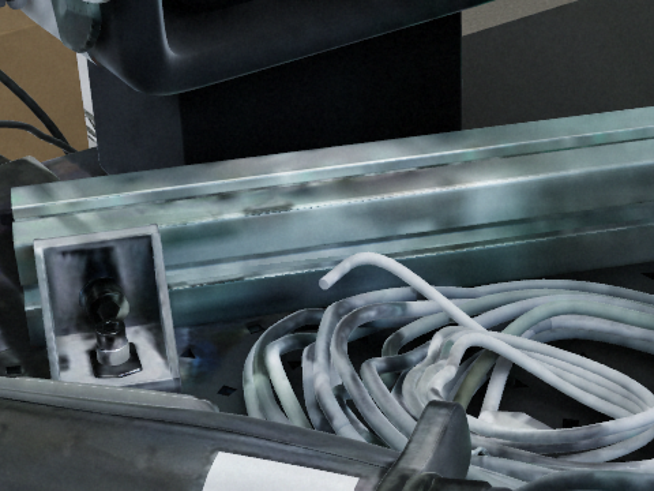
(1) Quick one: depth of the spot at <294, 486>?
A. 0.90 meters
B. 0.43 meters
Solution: B.
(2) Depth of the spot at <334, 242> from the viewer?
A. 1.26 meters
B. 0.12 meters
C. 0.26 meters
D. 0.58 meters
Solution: D.
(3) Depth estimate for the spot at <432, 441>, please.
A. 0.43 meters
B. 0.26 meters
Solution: A.
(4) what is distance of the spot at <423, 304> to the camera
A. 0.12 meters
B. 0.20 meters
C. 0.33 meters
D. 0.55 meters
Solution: D.
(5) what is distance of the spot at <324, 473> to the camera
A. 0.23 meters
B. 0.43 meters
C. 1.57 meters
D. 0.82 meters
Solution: B.
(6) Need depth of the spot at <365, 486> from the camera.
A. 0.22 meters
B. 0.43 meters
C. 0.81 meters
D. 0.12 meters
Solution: B.
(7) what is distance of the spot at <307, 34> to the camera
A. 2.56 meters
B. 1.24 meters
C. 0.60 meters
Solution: C.
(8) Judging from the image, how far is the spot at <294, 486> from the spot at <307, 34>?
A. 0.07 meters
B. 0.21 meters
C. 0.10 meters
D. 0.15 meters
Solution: B.
